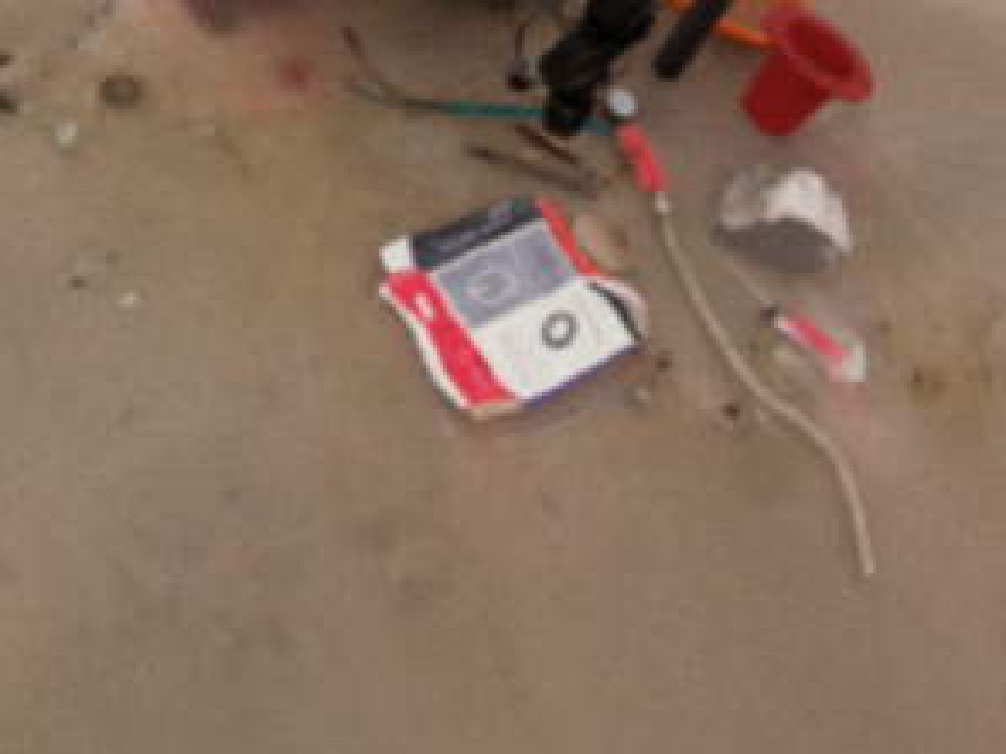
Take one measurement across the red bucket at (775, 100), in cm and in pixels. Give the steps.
Physical size ≈ 21.1 cm
Edges: (760, 64), (869, 94)
Size in the image = √((869 - 760)² + (94 - 64)²) = 113 px
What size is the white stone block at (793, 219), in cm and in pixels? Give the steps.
Physical size ≈ 22.6 cm
Edges: (726, 186), (850, 248)
Size in the image = √((850 - 726)² + (248 - 186)²) = 139 px
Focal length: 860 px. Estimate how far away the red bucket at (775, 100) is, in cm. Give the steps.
Distance from the camera = focal length × physical size / size in the image = 860 × 21.1 / 113 = 160.6 cm
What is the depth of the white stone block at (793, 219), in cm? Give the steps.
Distance from the camera = focal length × physical size / size in the image = 860 × 22.6 / 139 = 139.8 cm
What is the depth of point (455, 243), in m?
1.105
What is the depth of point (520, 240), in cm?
113.7
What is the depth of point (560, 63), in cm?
104.8
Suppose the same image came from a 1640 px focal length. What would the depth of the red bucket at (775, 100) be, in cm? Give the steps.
Distance from the camera = focal length × physical size / size in the image = 1640 × 21.1 / 113 = 306.2 cm
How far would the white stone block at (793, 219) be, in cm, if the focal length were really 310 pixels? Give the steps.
Distance from the camera = focal length × physical size / size in the image = 310 × 22.6 / 139 = 50.4 cm
